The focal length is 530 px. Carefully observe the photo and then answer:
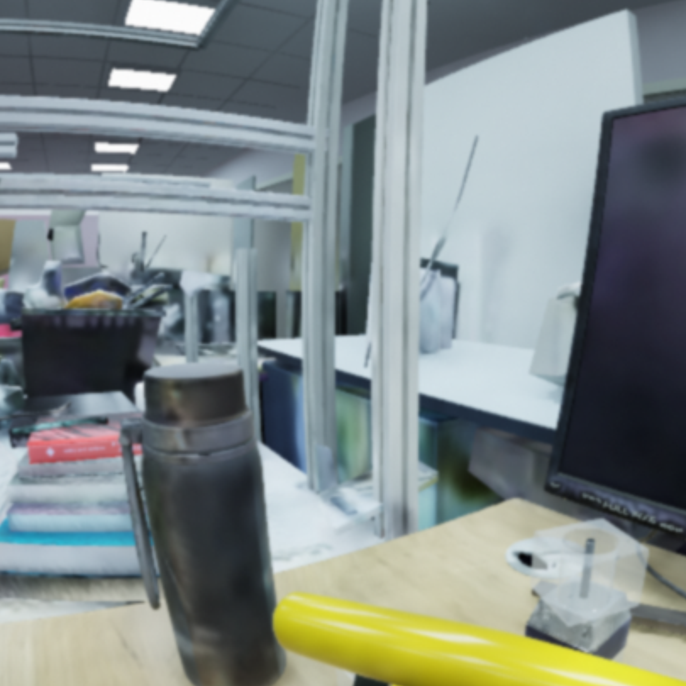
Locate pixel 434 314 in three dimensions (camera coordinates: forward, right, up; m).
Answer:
(1.536, 0.268, 0.085)

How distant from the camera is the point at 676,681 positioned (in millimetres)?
62

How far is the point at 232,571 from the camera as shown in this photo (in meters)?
0.312

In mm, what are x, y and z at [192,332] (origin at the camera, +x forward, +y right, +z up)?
(1820, -532, 33)

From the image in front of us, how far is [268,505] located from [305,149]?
55.4cm

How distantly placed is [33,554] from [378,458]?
444 mm

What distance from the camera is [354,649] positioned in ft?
0.277

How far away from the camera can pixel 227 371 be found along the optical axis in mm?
322

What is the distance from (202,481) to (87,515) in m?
0.335

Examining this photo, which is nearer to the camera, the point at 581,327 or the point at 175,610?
the point at 175,610

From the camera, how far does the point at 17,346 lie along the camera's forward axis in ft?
3.921

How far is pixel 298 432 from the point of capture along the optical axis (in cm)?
167.2

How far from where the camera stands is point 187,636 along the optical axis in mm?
318

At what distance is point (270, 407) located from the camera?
6.190 ft

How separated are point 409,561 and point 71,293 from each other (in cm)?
124.4

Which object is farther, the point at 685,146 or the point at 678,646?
the point at 685,146

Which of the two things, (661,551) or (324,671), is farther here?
(661,551)
